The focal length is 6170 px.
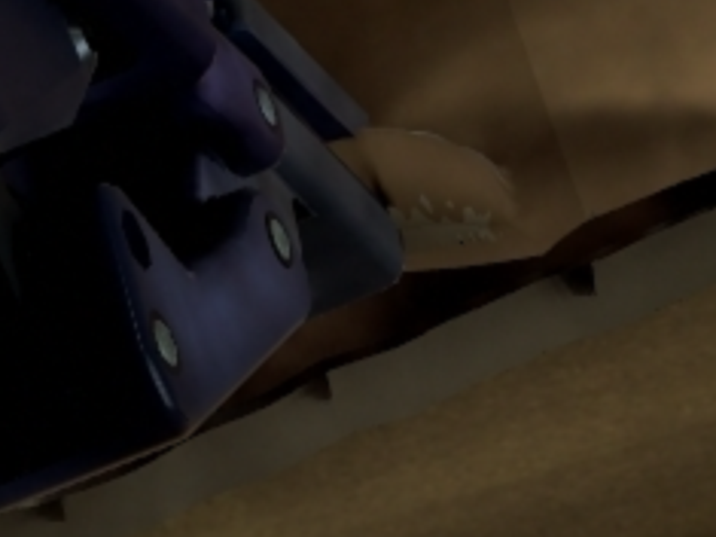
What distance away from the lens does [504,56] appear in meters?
0.656

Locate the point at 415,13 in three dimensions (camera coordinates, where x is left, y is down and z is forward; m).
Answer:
(-0.006, -0.027, 0.658)

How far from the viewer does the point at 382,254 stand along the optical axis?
2.089 feet

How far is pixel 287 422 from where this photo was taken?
658 millimetres

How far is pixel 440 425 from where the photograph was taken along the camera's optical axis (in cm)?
65.8

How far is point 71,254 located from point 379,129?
0.103m

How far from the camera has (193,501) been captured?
65.4 centimetres

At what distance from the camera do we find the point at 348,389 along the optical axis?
0.660 m

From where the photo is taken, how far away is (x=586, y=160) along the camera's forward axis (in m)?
0.652

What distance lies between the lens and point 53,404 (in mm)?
542

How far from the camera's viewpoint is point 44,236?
545 millimetres

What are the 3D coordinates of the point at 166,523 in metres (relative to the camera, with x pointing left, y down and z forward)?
(0.020, 0.027, 0.653)

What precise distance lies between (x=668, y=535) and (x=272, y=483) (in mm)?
43

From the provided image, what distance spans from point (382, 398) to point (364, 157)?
0.032 m

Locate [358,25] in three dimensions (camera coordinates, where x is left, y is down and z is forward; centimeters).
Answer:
(0.0, -2.6, 65.8)
